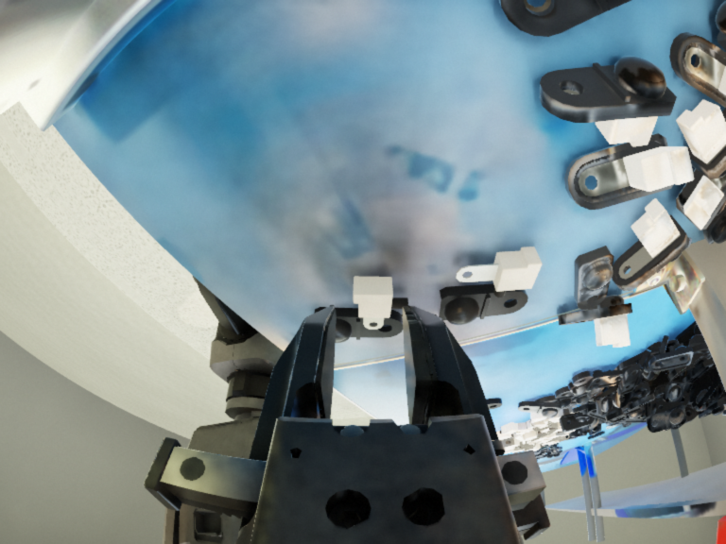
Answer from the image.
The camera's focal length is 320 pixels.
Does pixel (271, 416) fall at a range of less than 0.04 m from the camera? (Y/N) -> N.
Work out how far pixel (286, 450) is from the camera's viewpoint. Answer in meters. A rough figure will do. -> 0.04
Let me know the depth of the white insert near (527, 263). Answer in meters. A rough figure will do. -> 0.11
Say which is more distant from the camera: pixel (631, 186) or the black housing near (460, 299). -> black housing near (460, 299)
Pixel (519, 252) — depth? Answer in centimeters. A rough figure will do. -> 12
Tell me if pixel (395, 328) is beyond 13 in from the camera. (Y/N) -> N.
